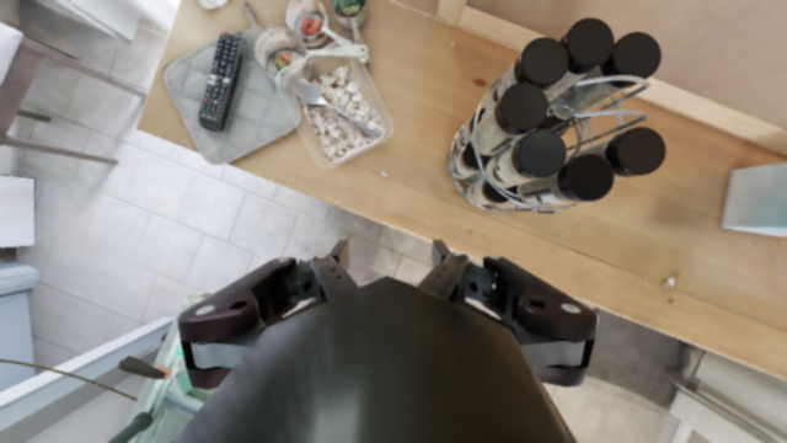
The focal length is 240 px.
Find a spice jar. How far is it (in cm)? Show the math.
Pixel: (501, 169)
Edge pixels: (499, 154), (514, 185)
Apparent size = √((514 - 499)² + (185 - 154)²) = 34 px
True size ≈ 3.8 cm
Distance = focal length × true size / apparent size = 240 × 3.8 / 34 = 26.8 cm
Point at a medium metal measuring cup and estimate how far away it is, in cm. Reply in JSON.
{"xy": [295, 9], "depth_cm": 43.3}
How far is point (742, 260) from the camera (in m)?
0.454
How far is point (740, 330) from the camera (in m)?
0.458
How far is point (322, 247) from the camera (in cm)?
134.3
